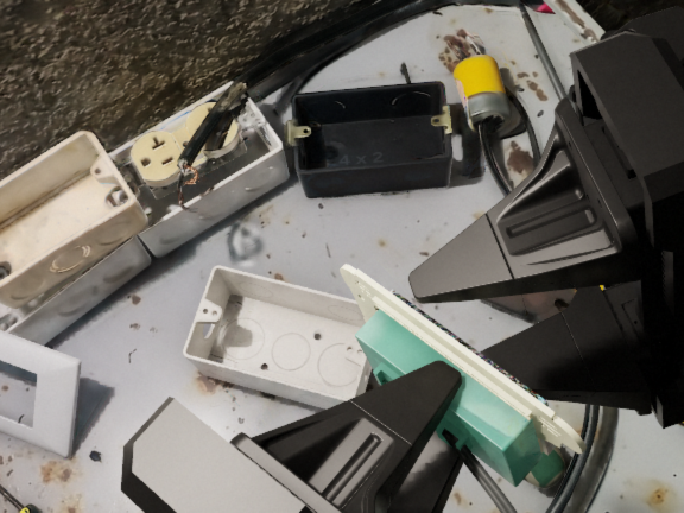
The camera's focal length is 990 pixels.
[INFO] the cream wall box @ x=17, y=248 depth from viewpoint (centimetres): 60.8
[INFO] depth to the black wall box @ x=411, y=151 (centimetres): 66.6
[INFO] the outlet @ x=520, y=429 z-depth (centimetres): 32.5
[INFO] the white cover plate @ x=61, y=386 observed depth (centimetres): 58.5
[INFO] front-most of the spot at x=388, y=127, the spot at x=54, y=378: spot at x=54, y=378
